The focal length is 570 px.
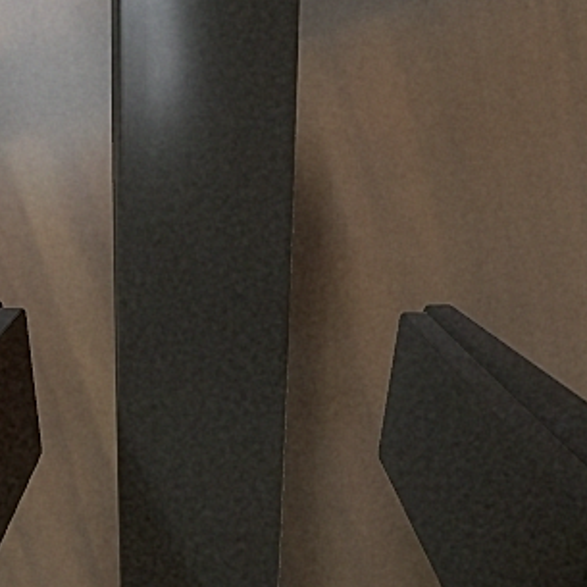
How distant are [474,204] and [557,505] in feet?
0.368

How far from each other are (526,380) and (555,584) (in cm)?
2.0

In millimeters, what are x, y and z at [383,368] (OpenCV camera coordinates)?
(21, 20, 147)

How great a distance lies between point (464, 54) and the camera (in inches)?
5.67

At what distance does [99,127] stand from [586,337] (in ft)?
0.421

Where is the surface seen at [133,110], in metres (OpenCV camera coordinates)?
(-0.022, -0.025, 0.079)

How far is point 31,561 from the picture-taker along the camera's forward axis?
0.136 m

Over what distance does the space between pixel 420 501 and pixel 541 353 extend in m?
0.097

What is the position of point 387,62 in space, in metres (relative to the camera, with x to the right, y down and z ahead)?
(0.020, -0.051, 0.141)

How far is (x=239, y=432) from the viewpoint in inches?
3.47

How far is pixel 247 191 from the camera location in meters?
0.082

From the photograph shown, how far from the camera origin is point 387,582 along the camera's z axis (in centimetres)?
15.2

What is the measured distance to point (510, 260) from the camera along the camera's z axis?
0.491 ft

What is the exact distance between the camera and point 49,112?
130 millimetres

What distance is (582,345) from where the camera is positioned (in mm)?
154

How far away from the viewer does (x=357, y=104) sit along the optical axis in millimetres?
141
